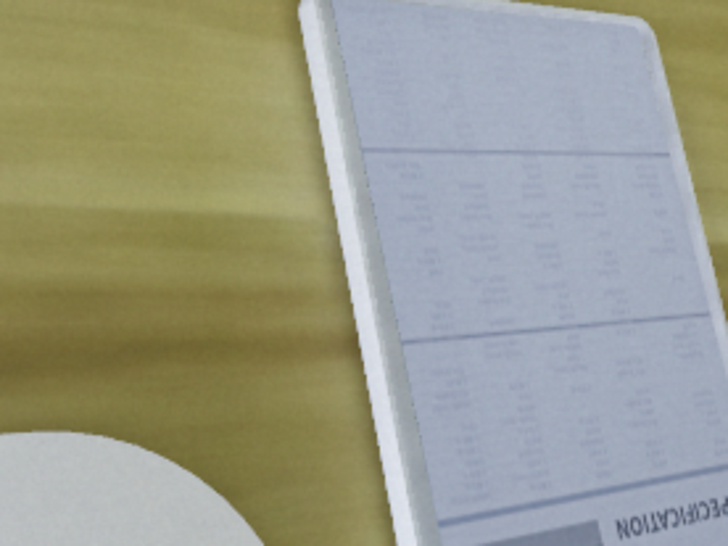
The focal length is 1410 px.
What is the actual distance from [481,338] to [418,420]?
0.041 metres

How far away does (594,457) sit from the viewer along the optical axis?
0.476 metres

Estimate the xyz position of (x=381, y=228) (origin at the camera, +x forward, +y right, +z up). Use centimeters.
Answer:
(45.0, 0.6, 1.4)

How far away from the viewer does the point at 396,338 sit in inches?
17.47

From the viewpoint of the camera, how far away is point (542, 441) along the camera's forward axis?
1.524 feet

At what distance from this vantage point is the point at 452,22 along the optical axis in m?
0.495

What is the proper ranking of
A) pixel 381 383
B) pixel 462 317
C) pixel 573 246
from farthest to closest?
pixel 573 246, pixel 462 317, pixel 381 383

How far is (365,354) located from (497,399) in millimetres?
50

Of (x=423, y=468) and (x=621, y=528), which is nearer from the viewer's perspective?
(x=423, y=468)

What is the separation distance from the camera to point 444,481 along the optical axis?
1.433 ft

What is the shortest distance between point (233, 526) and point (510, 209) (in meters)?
0.155

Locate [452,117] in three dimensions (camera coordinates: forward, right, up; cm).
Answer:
(48.2, 3.0, 5.4)

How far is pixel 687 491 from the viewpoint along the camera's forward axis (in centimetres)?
49.8

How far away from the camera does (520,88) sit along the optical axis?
0.506 meters

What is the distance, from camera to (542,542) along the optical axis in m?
0.453

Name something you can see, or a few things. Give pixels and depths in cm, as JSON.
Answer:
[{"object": "rectangular sheet", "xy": [502, 259], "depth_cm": 47.7}]

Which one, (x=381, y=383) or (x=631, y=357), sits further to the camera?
(x=631, y=357)

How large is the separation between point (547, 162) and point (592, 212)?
2.5 cm
